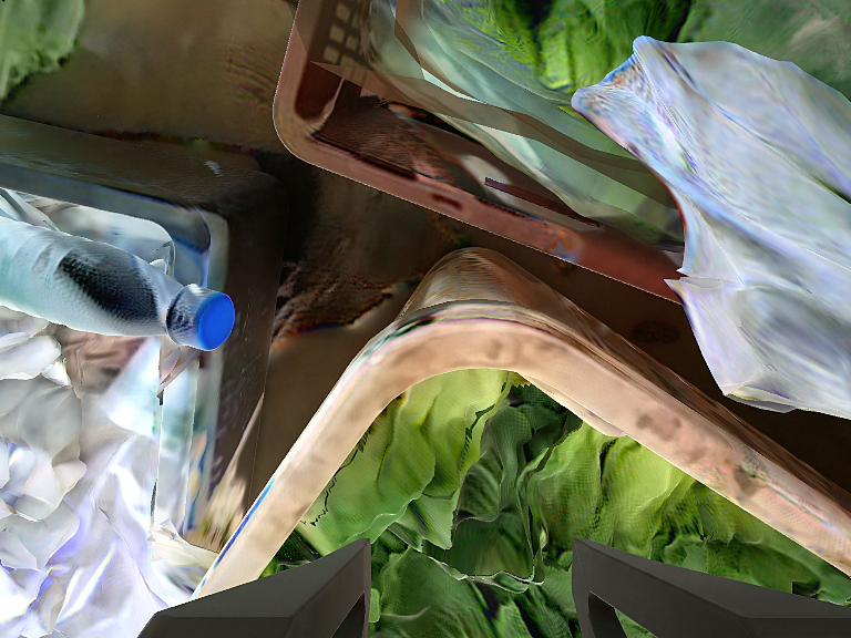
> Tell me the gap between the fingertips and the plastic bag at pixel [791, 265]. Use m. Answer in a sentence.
The Euclidean distance from the gripper fingertips to the plastic bag at pixel [791, 265] is 0.112 metres.
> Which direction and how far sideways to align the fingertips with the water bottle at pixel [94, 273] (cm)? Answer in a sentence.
I need to move sideways to line up with the water bottle at pixel [94, 273], and the move is 20.8 centimetres to the left.
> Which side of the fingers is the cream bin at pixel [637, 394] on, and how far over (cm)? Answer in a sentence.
The left/right displacement of the cream bin at pixel [637, 394] relative to the tool tip is 7.9 centimetres to the right.
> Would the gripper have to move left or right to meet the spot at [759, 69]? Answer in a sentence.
In this image, the spot at [759, 69] sits on the gripper's right.
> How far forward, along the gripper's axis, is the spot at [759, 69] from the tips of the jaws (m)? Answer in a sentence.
The forward offset of the spot at [759, 69] from the gripper's fingertips along the gripper's pointing direction is 0.009 metres.
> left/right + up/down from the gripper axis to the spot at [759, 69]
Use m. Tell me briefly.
Shift 0.067 metres to the right and 0.120 metres up.
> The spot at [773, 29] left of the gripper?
no
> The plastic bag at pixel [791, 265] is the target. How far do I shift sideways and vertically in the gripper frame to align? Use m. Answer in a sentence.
The gripper should go 0.083 metres to the right and 0.073 metres up.
